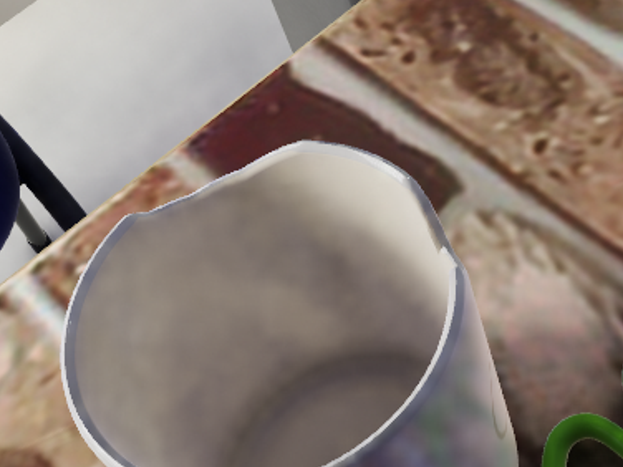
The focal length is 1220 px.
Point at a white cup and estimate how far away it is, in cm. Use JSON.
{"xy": [247, 332], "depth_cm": 28.6}
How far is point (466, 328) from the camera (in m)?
0.218
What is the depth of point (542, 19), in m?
0.377
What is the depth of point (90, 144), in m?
1.475
